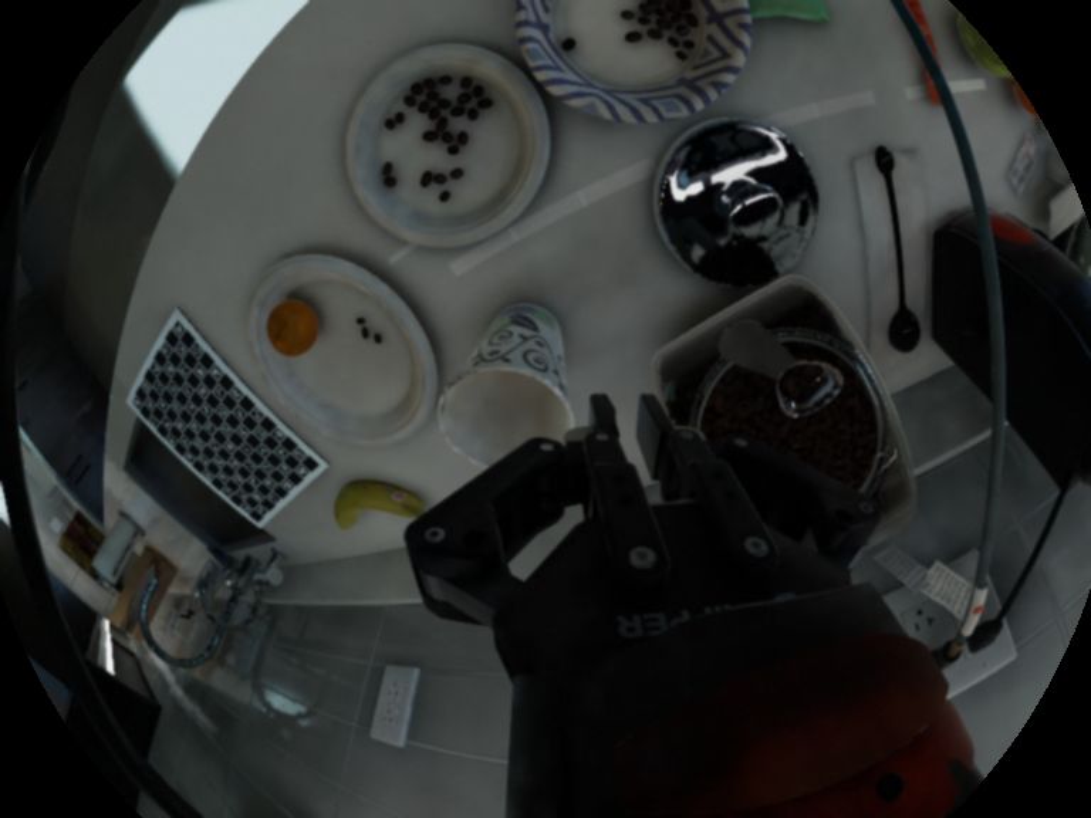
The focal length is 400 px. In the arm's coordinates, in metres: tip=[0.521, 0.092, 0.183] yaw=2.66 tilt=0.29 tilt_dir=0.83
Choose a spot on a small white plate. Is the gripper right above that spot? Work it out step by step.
Small white plate: at (512, 161)
Going straight down, the gripper lands at: (604, 279)
Gap right in the picture ~ -0.070 m
Gap up in the picture ~ 0.092 m
Picture right, in the arm's axes = (cos(yaw), sin(yaw)) = (cos(2.66), sin(2.66)) = (-0.886, 0.463)
Picture up, in the arm's axes = (-sin(yaw), cos(yaw)) = (-0.463, -0.886)
Move = gap right * picture right + gap up * picture up = -0.070 * (-0.886, 0.463) + 0.092 * (-0.463, -0.886) = (0.019, -0.114) m
Target = tip + move = (0.521, 0.092) + (0.019, -0.114) = (0.540, -0.022) m
Distance to move = sqrt(0.019**2 + (-0.114)**2) = 0.116 m
Lined up (within 0.02 m)? 0.116 >= 0.02, so no
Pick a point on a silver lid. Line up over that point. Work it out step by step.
Silver lid: at (715, 192)
Going straight down, the gripper lands at: (604, 279)
Gap right in the picture ~ 0.071 m
Gap up in the picture ~ 0.081 m
Picture right, in the arm's axes = (cos(yaw), sin(yaw)) = (cos(2.66), sin(2.66)) = (-0.886, 0.463)
Picture up, in the arm's axes = (-sin(yaw), cos(yaw)) = (-0.463, -0.886)
Move = gap right * picture right + gap up * picture up = 0.071 * (-0.886, 0.463) + 0.081 * (-0.463, -0.886) = (-0.100, -0.039) m
Target = tip + move = (0.521, 0.092) + (-0.100, -0.039) = (0.421, 0.053) m
Distance to move = sqrt((-0.100)**2 + (-0.039)**2) = 0.107 m
Lined up to begin with (within 0.02 m)? 0.107 >= 0.02, so no
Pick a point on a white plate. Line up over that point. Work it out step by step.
White plate: at (380, 386)
Going straight down, the gripper lands at: (604, 279)
Gap right in the picture ~ -0.218 m
Gap up in the picture ~ -0.115 m
Picture right, in the arm's axes = (cos(yaw), sin(yaw)) = (cos(2.66), sin(2.66)) = (-0.886, 0.463)
Picture up, in the arm's axes = (-sin(yaw), cos(yaw)) = (-0.463, -0.886)
Move = gap right * picture right + gap up * picture up = -0.218 * (-0.886, 0.463) + (-0.115) * (-0.463, -0.886) = (0.246, 0.001) m
Target = tip + move = (0.521, 0.092) + (0.246, 0.001) = (0.767, 0.093) m
Distance to move = sqrt(0.246**2 + 0.001**2) = 0.246 m
Lined up to begin with (within 0.02 m)? 0.246 >= 0.02, so no
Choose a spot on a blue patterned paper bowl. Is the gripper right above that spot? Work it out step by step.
Blue patterned paper bowl: at (645, 77)
Going straight down, the gripper lands at: (604, 279)
Gap right in the picture ~ 0.021 m
Gap up in the picture ~ 0.158 m
Picture right, in the arm's axes = (cos(yaw), sin(yaw)) = (cos(2.66), sin(2.66)) = (-0.886, 0.463)
Picture up, in the arm's axes = (-sin(yaw), cos(yaw)) = (-0.463, -0.886)
Move = gap right * picture right + gap up * picture up = 0.021 * (-0.886, 0.463) + 0.158 * (-0.463, -0.886) = (-0.092, -0.130) m
Target = tip + move = (0.521, 0.092) + (-0.092, -0.130) = (0.429, -0.038) m
Distance to move = sqrt((-0.092)**2 + (-0.130)**2) = 0.159 m
Lined up (within 0.02 m)? 0.159 >= 0.02, so no
